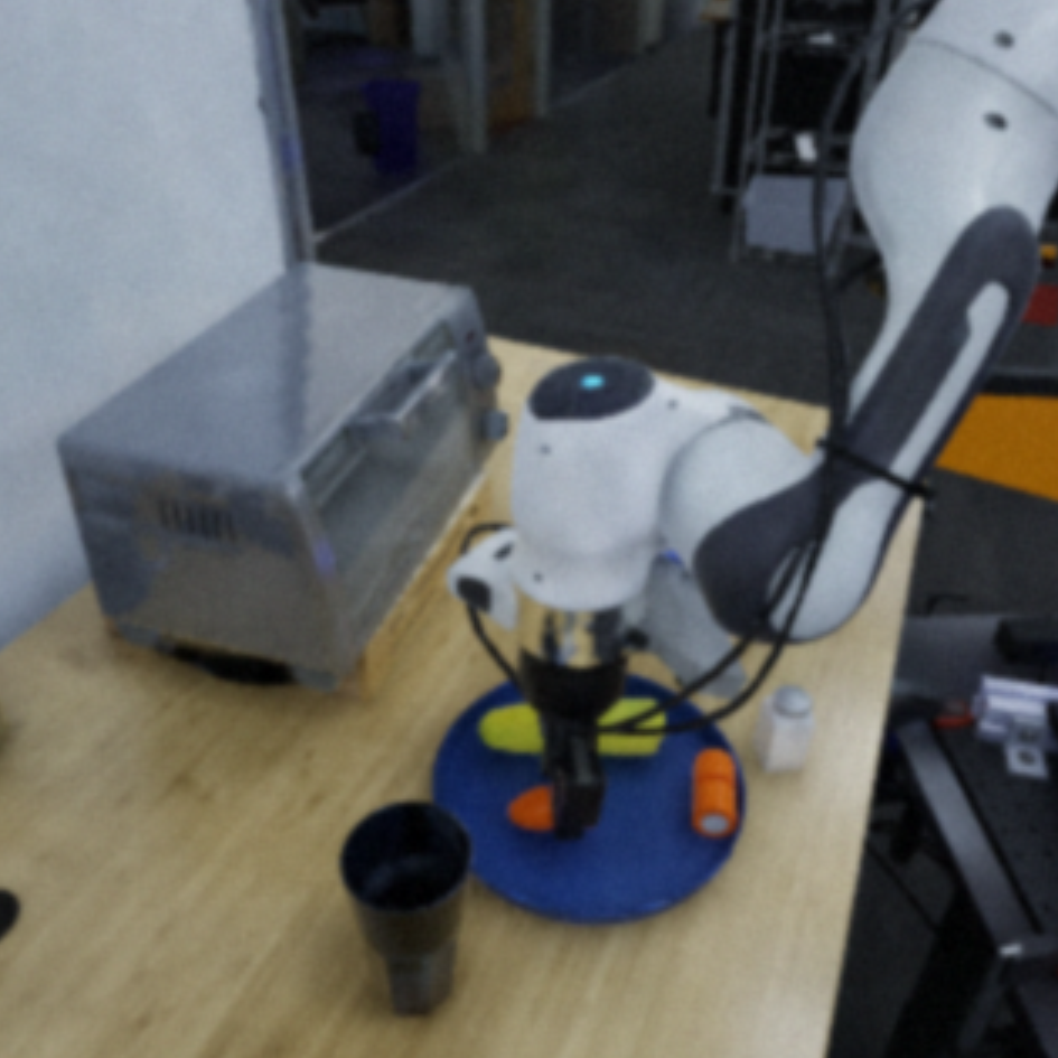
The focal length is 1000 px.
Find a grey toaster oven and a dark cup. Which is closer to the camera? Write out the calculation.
Grey toaster oven: pixel (387, 424), depth: about 76.3 cm
Dark cup: pixel (414, 901), depth: about 65.2 cm
Compare the depths: 65.2 < 76.3
Closer to the camera: dark cup
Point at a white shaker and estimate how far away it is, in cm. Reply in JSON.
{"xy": [780, 727], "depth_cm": 78.7}
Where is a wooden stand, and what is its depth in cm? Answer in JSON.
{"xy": [478, 508], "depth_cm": 104.3}
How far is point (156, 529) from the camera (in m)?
0.756
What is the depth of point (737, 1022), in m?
0.642
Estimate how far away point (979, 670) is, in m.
1.069
